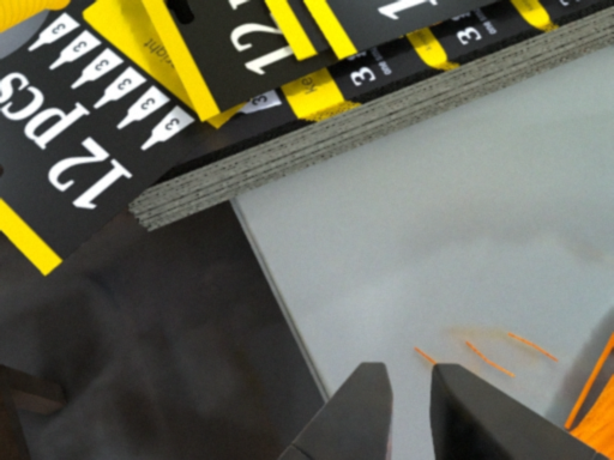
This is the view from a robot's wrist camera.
the depth at the spot at pixel (559,103)? -> 303 mm.
Tell me the distance from the viewpoint to the spot at pixel (605,301). -> 263 mm.
Q: distance between the spot at pixel (559,103) and the spot at pixel (275,34)? -> 138 mm.
